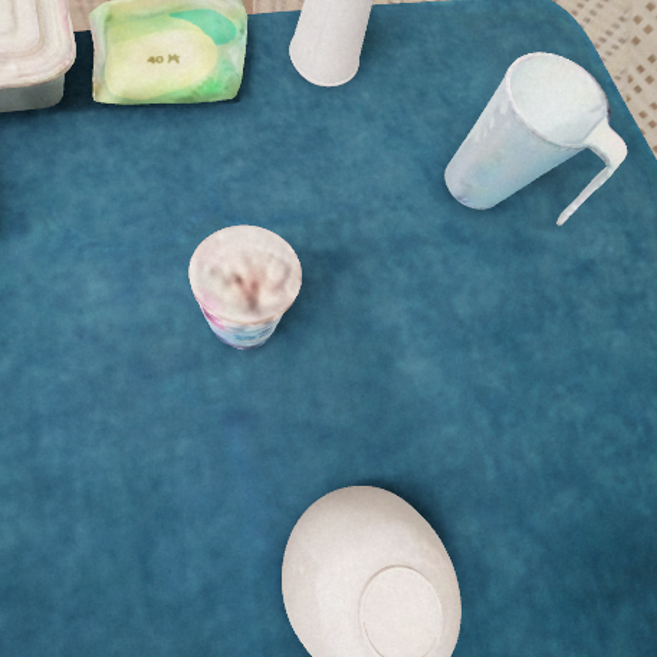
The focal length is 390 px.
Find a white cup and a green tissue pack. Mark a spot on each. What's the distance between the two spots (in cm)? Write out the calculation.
White cup: pixel (332, 32), depth ≈ 33.6 cm
Green tissue pack: pixel (163, 30), depth ≈ 32.7 cm
Difference across the image ≈ 14.3 cm
Depth difference = 33.6 - 32.7 = 0.9 cm
Distance = √(difference across the image² + depth difference²) = √(14.3² + 0.9²) = 14.3 cm
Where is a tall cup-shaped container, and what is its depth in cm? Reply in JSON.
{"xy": [526, 134], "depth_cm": 27.3}
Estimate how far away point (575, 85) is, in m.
0.298
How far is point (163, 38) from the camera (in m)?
0.324
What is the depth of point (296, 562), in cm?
24.9
